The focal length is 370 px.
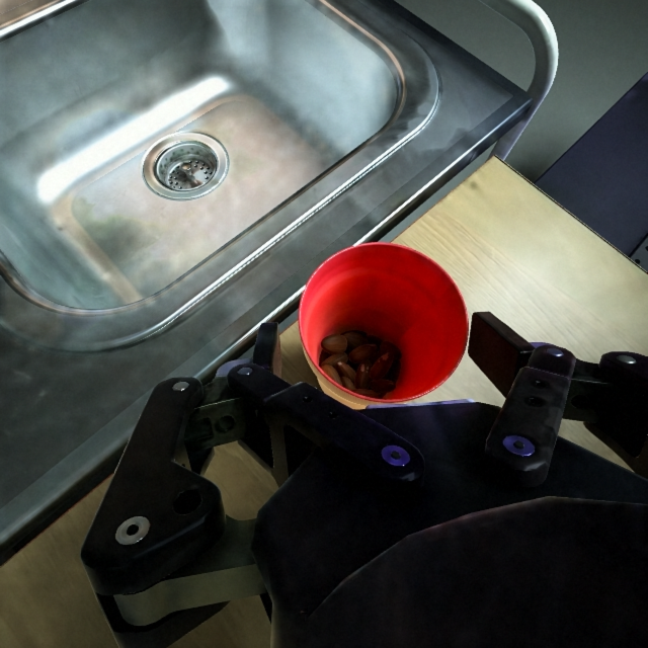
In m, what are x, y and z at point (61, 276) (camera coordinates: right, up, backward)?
(-0.276, 0.049, -0.390)

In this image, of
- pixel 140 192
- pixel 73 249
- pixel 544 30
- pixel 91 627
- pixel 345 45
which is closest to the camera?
pixel 91 627

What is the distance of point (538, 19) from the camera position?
1.049 feet

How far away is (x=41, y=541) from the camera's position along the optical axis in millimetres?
220

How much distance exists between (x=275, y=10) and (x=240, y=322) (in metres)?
0.42

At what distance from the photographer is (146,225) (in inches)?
18.69

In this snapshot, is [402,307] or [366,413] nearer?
[366,413]

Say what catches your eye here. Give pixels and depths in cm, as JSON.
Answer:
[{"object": "almond", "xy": [337, 345], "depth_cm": 23.7}, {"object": "sink strainer", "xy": [187, 165], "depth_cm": 51.1}, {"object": "red cup", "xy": [347, 288], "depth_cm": 20.3}]

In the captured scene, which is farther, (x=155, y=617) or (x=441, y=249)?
(x=441, y=249)

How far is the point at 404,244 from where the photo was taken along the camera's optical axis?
0.30 meters

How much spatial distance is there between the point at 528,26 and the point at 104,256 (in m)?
0.50

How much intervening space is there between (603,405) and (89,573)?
0.14 meters

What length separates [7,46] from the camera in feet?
1.24

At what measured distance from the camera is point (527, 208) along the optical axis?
31.1 cm

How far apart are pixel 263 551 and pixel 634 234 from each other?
1.934 feet

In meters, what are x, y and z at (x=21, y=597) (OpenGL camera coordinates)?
(-0.171, -0.155, -0.211)

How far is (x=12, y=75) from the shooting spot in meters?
0.40

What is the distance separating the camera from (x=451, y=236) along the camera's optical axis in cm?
30.0
